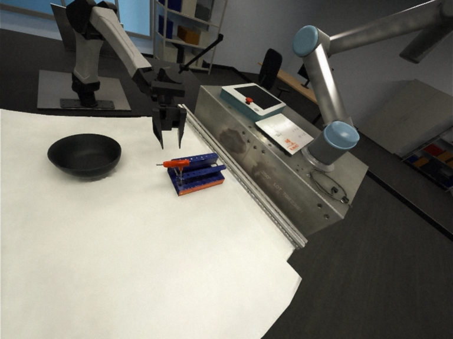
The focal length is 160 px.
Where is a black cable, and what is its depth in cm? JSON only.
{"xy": [334, 189], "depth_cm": 54.7}
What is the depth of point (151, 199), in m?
0.52
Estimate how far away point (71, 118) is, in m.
0.60
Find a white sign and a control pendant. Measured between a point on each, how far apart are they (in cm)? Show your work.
White sign: pixel (276, 123), depth ≈ 69.9 cm
Control pendant: pixel (261, 107), depth ≈ 70.7 cm
Difference in the image plane ≈ 9.9 cm
Depth difference = 70.7 - 69.9 = 0.8 cm
Straight-line distance = √(difference in the image plane² + depth difference²) = √(9.9² + 0.8²) = 9.9 cm
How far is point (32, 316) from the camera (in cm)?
28.8
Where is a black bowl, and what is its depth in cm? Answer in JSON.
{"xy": [75, 163], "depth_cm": 50.6}
